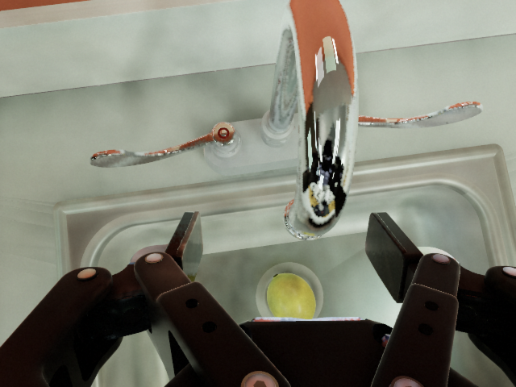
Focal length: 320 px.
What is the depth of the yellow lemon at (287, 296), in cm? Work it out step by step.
Physical size: about 5.8 cm
Edges: (267, 296), (314, 296)
Size in the image = 314 - 267 = 47 px
Distance from the camera = focal length * physical size / size in the image = 320 * 5.8 / 47 = 39.5 cm
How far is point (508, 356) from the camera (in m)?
0.095
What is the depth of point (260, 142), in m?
0.323
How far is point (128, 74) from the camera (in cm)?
33.9
